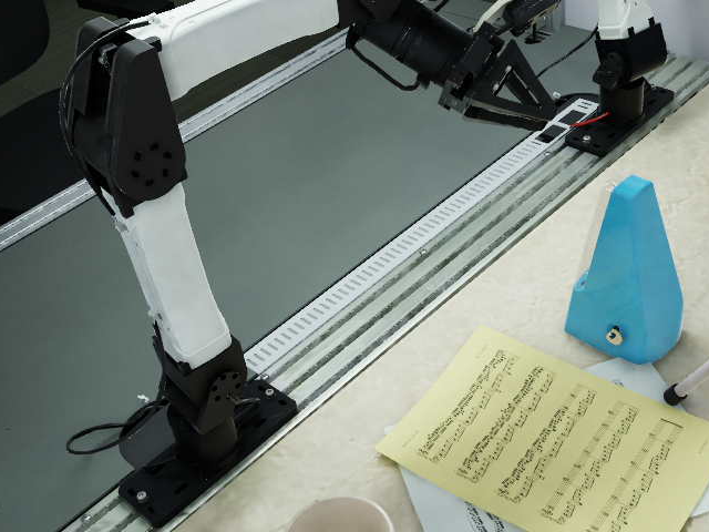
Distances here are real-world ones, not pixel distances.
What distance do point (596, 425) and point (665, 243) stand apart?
0.669 feet

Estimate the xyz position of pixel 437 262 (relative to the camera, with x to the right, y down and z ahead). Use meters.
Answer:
(0.106, -0.005, 1.231)

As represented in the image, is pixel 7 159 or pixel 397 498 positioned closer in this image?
pixel 397 498

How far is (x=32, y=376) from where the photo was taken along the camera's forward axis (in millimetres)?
1160

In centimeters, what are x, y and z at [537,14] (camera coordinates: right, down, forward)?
(17.4, -23.8, 91.2)

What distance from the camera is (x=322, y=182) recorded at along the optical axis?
1.404m

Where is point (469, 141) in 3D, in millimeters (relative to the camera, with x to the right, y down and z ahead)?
(171, -186, 1437)

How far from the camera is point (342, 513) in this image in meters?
0.803

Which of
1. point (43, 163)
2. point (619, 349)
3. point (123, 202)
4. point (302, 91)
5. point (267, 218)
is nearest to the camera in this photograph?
point (123, 202)

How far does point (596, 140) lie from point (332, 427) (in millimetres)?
621

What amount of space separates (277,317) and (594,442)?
415mm

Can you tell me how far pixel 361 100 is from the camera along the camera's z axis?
1.578 metres

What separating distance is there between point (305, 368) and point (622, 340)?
0.356 metres

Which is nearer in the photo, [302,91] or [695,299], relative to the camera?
[695,299]

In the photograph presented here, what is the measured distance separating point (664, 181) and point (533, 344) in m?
0.364

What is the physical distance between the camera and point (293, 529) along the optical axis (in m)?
0.780

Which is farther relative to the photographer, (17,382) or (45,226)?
(45,226)

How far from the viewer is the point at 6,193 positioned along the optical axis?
6.688 ft

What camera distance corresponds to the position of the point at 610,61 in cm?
133.4

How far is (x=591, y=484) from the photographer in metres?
0.929

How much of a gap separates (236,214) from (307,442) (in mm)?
448

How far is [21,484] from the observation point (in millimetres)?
1028

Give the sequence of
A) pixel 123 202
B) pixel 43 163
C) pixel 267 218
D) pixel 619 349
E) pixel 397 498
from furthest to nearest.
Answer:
pixel 43 163, pixel 267 218, pixel 619 349, pixel 397 498, pixel 123 202
